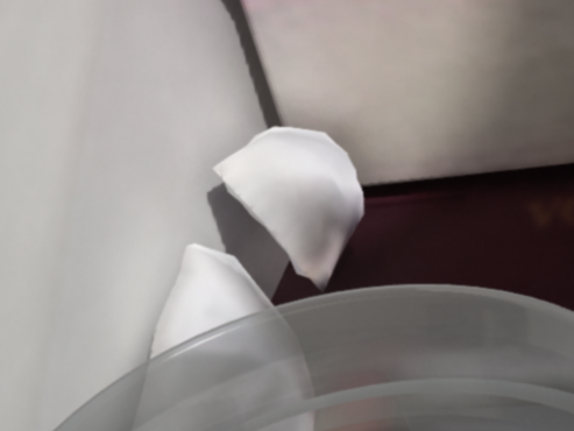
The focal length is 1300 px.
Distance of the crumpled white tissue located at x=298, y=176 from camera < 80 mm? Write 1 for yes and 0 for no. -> 0
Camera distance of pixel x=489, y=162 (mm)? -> 216 mm
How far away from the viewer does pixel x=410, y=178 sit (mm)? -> 222 mm
